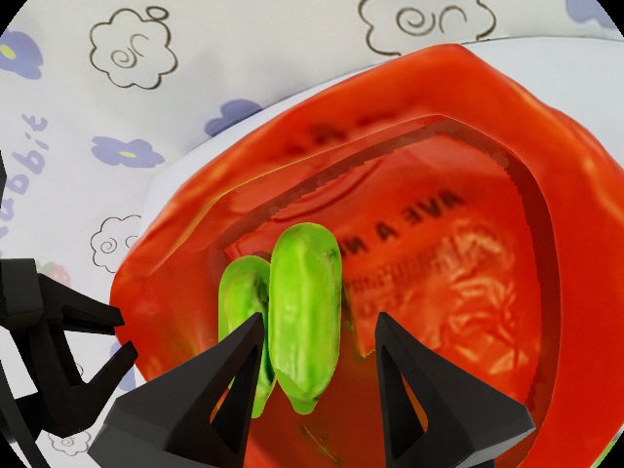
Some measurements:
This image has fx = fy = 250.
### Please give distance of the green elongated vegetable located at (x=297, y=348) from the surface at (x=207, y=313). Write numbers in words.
Ninety-five millimetres.

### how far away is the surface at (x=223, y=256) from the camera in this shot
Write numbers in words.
Two hundred sixteen millimetres.

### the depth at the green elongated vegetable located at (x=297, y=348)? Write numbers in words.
One hundred twenty-nine millimetres.

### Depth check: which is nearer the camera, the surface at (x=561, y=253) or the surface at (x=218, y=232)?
The surface at (x=561, y=253).

